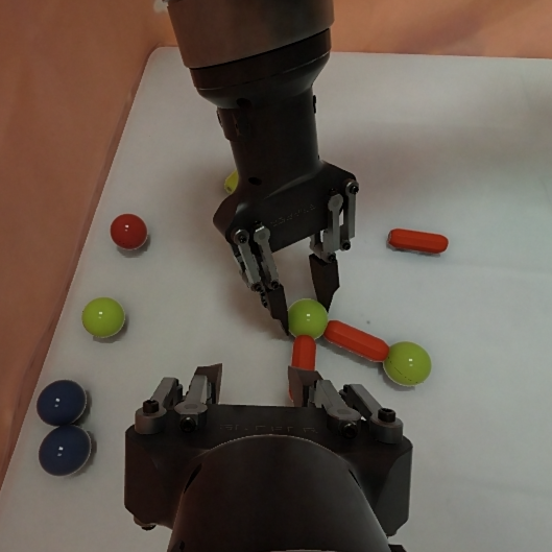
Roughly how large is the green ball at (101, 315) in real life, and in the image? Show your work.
True span ≈ 3.3 cm
Edges: (88, 302), (117, 331)
Span in the image = √((117 - 88)² + (331 - 302)²) = 41 px
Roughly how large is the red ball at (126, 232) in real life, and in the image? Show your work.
True span ≈ 3.4 cm
Edges: (109, 232), (147, 232)
Span in the image = 147 - 109 = 38 px
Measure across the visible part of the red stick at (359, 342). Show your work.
True span ≈ 5.1 cm
Edges: (325, 327), (387, 355)
Span in the image = √((387 - 325)² + (355 - 327)²) = 68 px
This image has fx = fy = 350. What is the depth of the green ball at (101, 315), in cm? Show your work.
Distance from the camera = focal length · true span / span in the image = 350 · 3.3 / 41 = 28.2 cm
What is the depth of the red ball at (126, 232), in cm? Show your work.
Distance from the camera = focal length · true span / span in the image = 350 · 3.4 / 38 = 31.3 cm
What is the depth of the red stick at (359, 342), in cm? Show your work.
Distance from the camera = focal length · true span / span in the image = 350 · 5.1 / 68 = 26.2 cm
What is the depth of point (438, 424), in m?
0.271
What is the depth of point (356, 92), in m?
0.433
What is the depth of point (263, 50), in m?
0.143
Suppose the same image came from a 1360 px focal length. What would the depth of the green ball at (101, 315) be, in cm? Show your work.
Distance from the camera = focal length · true span / span in the image = 1360 · 3.3 / 41 = 109.5 cm
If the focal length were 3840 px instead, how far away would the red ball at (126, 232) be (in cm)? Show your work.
Distance from the camera = focal length · true span / span in the image = 3840 · 3.4 / 38 = 343.6 cm
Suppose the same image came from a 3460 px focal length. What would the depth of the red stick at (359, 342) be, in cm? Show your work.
Distance from the camera = focal length · true span / span in the image = 3460 · 5.1 / 68 = 259.5 cm
